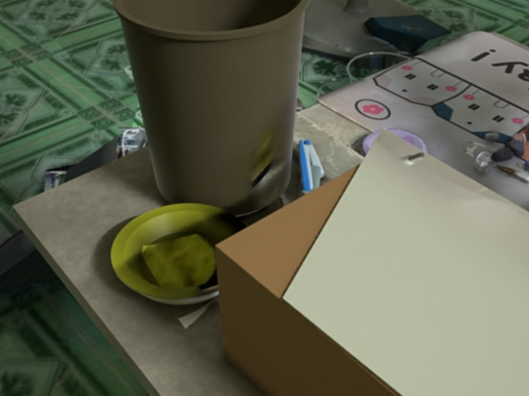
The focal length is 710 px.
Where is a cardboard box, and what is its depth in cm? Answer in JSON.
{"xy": [300, 373], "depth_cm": 42.3}
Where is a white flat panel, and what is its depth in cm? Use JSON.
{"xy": [441, 317], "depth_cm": 39.1}
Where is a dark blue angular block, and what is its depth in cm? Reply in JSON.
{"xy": [398, 31], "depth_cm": 129.5}
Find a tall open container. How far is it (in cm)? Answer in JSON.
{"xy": [229, 24], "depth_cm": 61.8}
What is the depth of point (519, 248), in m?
0.433
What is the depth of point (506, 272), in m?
0.418
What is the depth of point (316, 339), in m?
0.388
